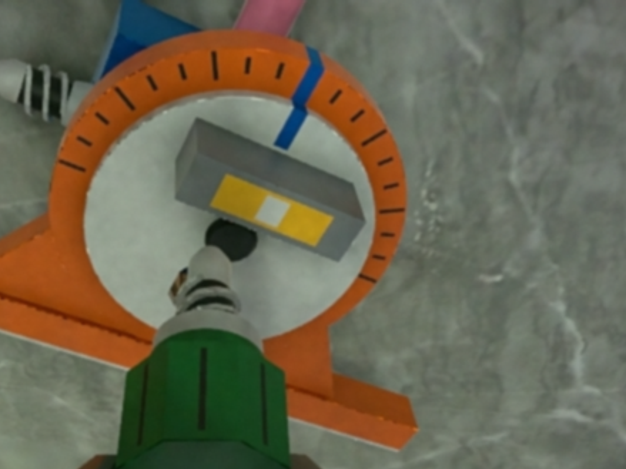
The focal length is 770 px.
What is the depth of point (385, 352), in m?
0.306
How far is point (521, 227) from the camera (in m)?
0.269
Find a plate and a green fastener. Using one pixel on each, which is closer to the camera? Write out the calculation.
Plate: at (304, 258), depth ≈ 21.0 cm
Green fastener: at (208, 367), depth ≈ 13.5 cm
Compare the depths: 13.5 < 21.0
Closer to the camera: green fastener
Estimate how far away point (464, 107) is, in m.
0.238
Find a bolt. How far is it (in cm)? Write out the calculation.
Position in the image: (64, 96)
Opposite edges: (29, 113), (48, 65)
Size in the image = √((48 - 29)² + (113 - 65)²) = 52 px
True size ≈ 1.4 cm
Depth = focal length × true size / size in the image = 770 × 1.4 / 52 = 20.7 cm
